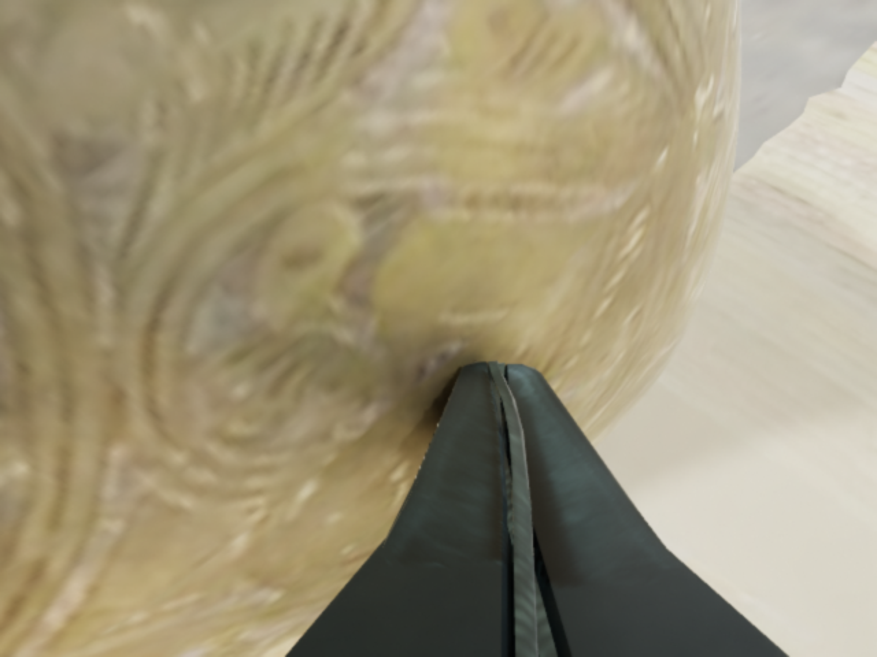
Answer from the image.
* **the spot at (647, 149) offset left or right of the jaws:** Right: 1.4 cm
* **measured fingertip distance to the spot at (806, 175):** 31.6 cm
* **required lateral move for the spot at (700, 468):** Right
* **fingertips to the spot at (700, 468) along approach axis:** 13.8 cm
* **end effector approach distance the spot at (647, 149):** 1.3 cm
